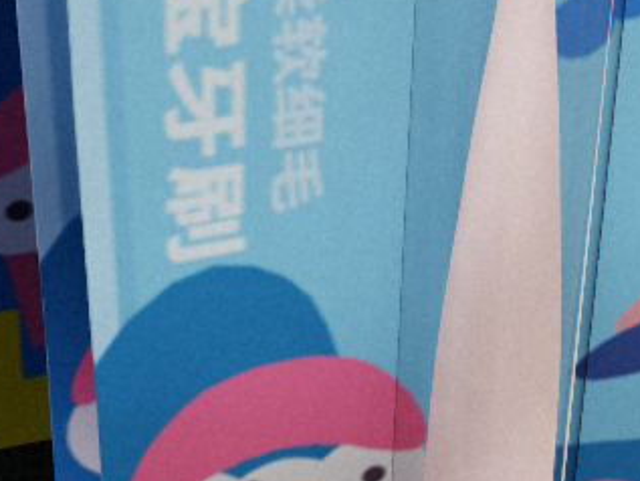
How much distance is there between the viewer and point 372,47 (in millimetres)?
223

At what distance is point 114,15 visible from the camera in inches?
8.31

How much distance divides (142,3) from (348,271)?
4.2 cm

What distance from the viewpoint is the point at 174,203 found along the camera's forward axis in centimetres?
22.5

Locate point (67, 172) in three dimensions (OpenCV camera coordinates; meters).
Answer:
(-0.028, -0.008, 0.246)

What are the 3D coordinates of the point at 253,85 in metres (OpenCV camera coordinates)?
(-0.007, -0.015, 0.221)

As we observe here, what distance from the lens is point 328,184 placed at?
0.231 m

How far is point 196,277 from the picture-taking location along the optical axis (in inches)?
9.11

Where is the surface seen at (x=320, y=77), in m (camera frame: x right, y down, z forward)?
(0.000, -0.016, 0.223)

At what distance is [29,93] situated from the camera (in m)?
0.239

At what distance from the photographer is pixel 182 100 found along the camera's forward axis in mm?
219

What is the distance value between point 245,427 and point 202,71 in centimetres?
4.6

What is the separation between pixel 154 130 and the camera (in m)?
0.220

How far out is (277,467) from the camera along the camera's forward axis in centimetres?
25.0
